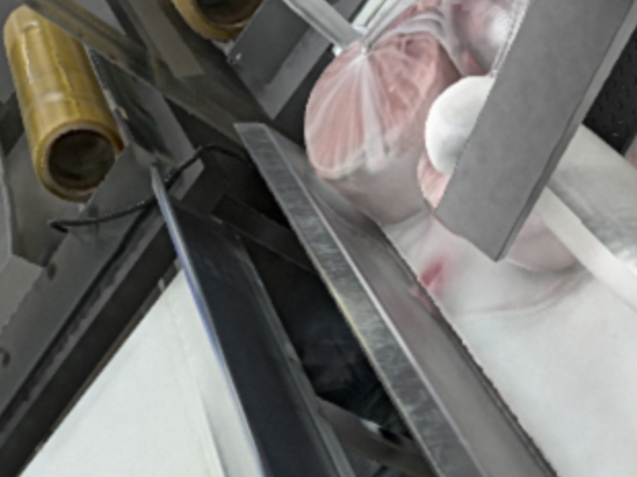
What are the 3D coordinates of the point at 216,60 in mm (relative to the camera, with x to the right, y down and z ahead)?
(-102, -180, 1037)

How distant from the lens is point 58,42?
122.7cm

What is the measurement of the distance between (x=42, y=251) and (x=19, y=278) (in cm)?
16.4

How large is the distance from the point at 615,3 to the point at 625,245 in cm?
6.3

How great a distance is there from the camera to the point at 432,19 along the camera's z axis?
696mm

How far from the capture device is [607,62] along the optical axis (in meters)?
0.211

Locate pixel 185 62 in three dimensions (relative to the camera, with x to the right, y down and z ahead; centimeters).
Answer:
(-12.0, -16.0, 93.6)

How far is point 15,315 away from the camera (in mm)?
1074

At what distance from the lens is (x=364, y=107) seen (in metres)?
0.712

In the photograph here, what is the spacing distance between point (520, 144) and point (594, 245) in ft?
0.115

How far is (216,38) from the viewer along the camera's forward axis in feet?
3.204

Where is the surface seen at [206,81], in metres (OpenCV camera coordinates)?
(-0.099, -0.140, 0.914)

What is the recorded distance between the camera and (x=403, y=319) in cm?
62.9

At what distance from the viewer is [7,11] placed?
1.964m

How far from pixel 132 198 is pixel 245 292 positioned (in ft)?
0.755

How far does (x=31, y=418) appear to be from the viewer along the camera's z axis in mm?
1115
